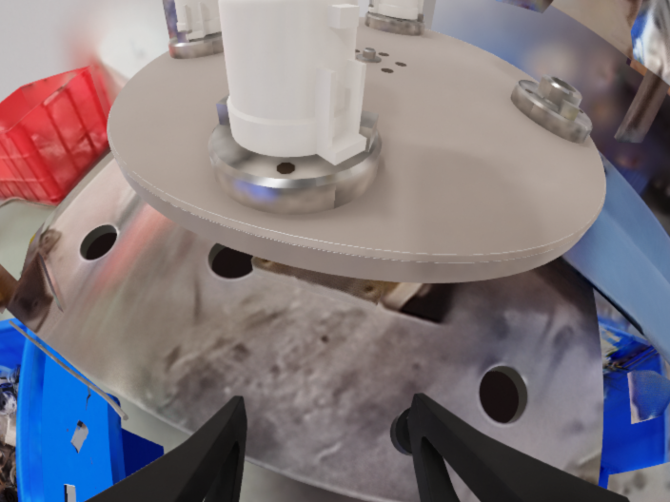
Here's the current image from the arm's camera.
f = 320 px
Lateral shift needed to align the end effector with the spot at pixel <409, 401>?
Answer: 54 millimeters to the right
Of the spot at pixel <517, 241> and the spot at pixel <536, 377>, which do my fingertips lie closer to?
Answer: the spot at pixel <517, 241>
How far does the hand have to reach forward to get level with the spot at pixel <409, 401>?
Answer: about 60 millimeters
